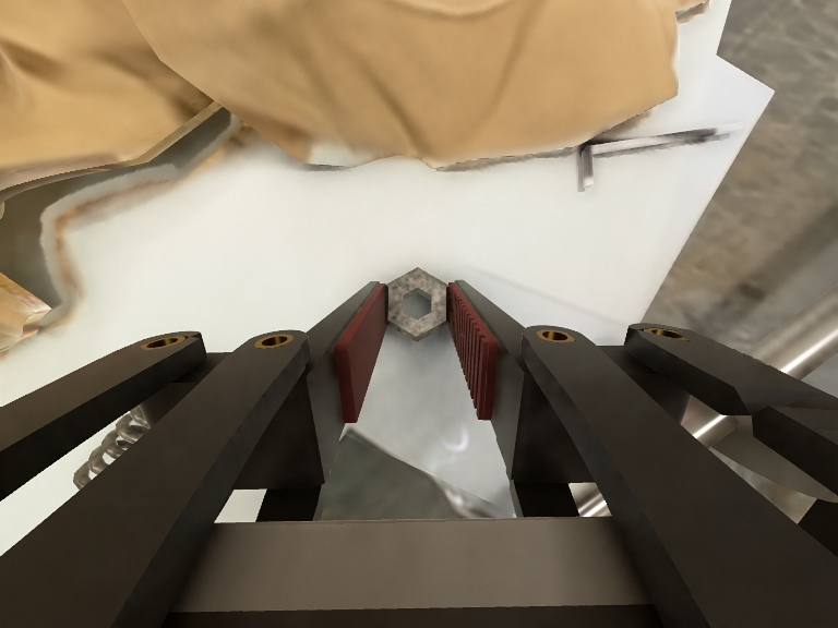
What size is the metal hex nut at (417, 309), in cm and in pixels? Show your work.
True size ≈ 3.4 cm
Opposite edges: (417, 267), (417, 342)
Apparent size = 342 − 267 = 75 px
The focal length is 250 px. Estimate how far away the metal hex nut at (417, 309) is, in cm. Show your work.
Distance from the camera = focal length × true size / apparent size = 250 × 3.4 / 75 = 11.3 cm
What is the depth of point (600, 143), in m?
0.14
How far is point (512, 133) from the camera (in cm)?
12.8
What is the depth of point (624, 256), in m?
0.13
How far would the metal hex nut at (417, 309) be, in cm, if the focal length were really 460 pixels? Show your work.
Distance from the camera = focal length × true size / apparent size = 460 × 3.4 / 75 = 20.9 cm
